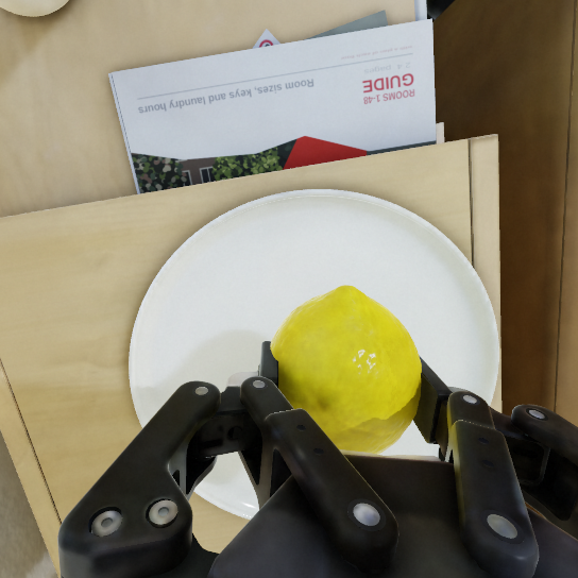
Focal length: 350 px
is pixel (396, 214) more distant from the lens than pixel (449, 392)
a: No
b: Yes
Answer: b
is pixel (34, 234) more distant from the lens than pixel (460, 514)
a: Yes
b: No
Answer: a
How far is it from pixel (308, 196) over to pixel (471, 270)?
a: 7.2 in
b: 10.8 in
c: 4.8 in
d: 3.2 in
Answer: c
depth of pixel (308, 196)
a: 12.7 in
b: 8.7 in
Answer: b
